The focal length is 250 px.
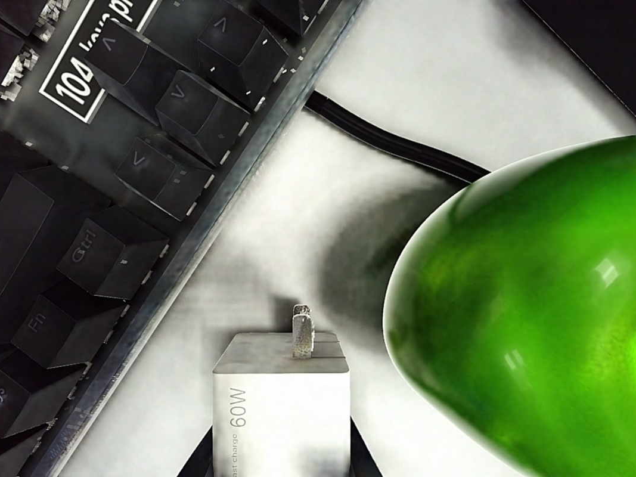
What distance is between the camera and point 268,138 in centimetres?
7.5

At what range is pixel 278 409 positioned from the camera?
0.07 meters

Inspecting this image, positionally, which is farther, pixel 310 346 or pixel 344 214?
pixel 344 214

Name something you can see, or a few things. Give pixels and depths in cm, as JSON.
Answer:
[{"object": "black cable", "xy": [377, 136], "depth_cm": 10.0}, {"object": "white charger plug", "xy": [303, 371], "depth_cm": 7.6}]

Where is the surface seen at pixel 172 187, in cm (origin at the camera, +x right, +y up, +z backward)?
(-3.7, 1.3, -6.0)

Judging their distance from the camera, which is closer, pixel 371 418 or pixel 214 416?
pixel 214 416

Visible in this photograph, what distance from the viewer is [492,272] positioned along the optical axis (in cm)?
4.6

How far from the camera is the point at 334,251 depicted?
0.11 metres

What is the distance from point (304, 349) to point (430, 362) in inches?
1.65

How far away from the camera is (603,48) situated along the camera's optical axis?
0.337 feet

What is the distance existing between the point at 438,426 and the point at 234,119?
0.14 meters

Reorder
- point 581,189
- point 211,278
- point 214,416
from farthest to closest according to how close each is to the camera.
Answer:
point 211,278, point 214,416, point 581,189

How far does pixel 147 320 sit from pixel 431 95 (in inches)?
5.40

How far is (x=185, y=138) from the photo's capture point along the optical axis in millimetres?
62

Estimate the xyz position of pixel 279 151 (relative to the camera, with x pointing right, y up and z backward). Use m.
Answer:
(-0.017, 0.037, -0.103)

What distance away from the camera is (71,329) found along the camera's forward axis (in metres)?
0.06

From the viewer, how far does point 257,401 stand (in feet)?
0.24

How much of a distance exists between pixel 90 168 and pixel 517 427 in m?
0.12
